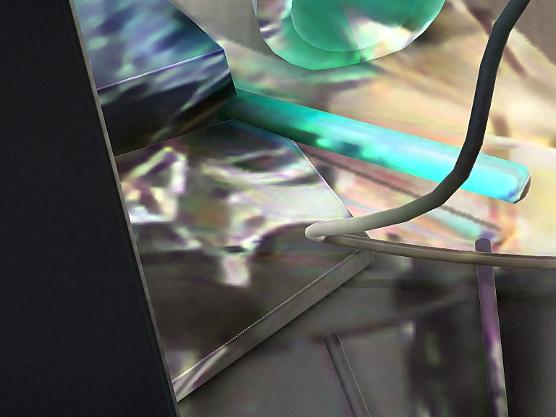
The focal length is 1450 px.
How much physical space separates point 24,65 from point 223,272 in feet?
0.50

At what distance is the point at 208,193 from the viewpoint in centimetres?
48.4

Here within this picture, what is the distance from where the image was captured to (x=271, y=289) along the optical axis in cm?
45.4

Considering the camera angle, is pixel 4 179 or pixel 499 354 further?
pixel 499 354

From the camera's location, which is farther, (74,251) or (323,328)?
(323,328)

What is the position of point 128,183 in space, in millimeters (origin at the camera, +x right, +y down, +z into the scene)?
(-50, -8, 490)

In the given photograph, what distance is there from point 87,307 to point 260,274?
0.10 m

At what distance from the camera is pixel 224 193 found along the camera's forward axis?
19.03 inches

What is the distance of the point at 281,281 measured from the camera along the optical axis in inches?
17.94

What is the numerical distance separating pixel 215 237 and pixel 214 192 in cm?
2.0

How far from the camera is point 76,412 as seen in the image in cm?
38.4

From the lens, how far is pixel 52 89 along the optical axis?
12.84 inches

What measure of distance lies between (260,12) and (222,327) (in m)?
0.12

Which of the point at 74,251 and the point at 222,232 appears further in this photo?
the point at 222,232

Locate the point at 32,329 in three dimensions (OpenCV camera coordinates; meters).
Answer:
(-0.062, 0.031, 0.366)

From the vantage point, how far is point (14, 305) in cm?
36.1

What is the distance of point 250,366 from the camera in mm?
451
